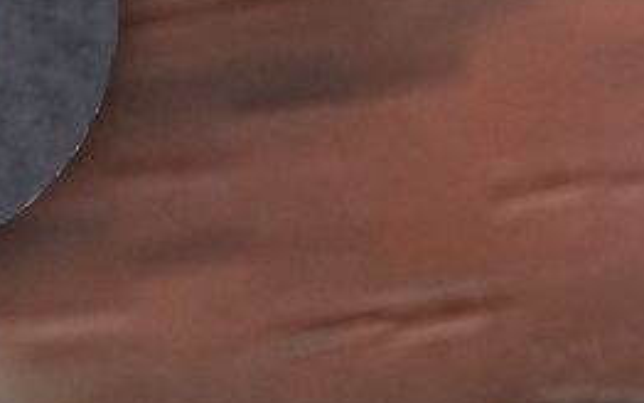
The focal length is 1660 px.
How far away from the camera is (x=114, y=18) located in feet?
0.55

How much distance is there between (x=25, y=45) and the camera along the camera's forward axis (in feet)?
0.55

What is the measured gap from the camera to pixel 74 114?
0.17 meters

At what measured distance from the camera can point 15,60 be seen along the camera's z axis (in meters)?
0.17
